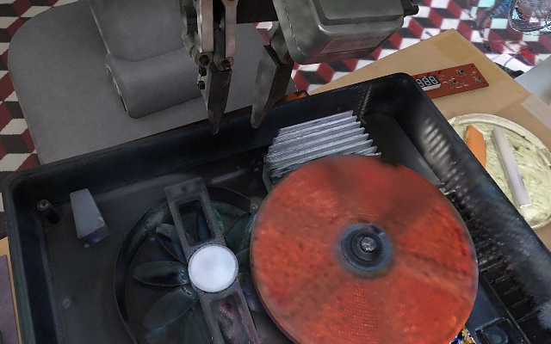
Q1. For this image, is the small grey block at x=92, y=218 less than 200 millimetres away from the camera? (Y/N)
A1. N

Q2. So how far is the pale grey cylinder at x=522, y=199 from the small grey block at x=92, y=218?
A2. 418 millimetres

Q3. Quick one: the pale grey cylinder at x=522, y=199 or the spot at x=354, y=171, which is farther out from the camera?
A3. The pale grey cylinder at x=522, y=199

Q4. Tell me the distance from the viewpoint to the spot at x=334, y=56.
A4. 174 millimetres

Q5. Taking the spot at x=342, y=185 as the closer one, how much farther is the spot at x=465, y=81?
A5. 219 millimetres

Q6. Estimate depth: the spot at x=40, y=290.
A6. 287 millimetres

